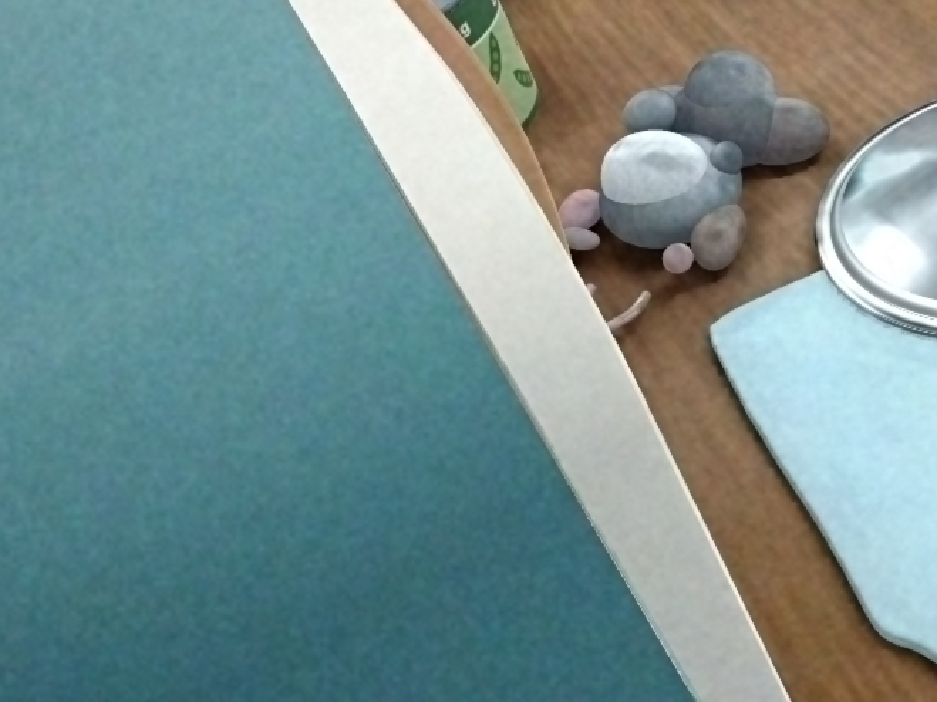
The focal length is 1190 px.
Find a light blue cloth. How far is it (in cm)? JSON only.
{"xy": [870, 422], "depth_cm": 26.2}
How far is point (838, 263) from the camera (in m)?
0.30
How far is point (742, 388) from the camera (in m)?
0.28
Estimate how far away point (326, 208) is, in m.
0.11
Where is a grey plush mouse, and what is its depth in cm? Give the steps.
Pixel: (644, 203)
Edges: (629, 244), (769, 70)
Span in pixels = sqrt((769 - 629)^2 + (244 - 70)^2) = 223 px
Physical span ≈ 6.4 cm
Depth = focal length * physical span / span in pixels = 1190 * 6.4 / 223 = 34.2 cm
